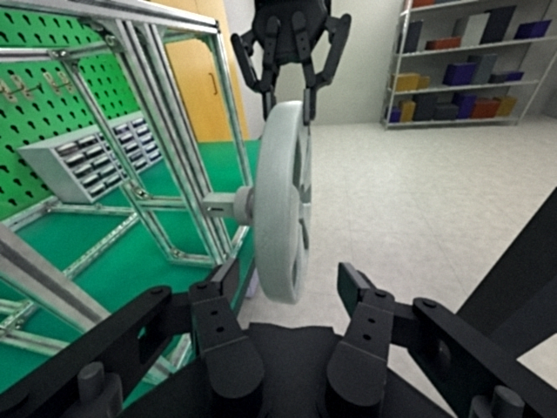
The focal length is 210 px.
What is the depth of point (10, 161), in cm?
69.3
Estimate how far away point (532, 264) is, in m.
0.56
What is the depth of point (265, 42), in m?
0.23
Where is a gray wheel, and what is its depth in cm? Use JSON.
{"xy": [286, 197], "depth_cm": 18.4}
